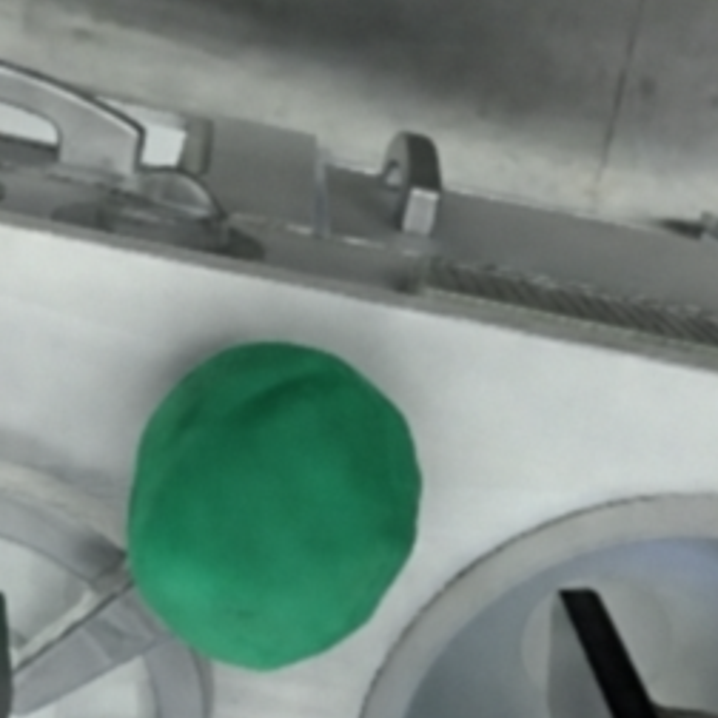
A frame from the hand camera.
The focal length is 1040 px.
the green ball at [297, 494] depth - 195 mm
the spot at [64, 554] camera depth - 250 mm
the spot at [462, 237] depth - 379 mm
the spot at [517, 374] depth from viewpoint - 253 mm
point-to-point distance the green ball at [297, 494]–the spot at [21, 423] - 91 mm
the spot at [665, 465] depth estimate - 262 mm
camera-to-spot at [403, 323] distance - 248 mm
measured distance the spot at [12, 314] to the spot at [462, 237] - 184 mm
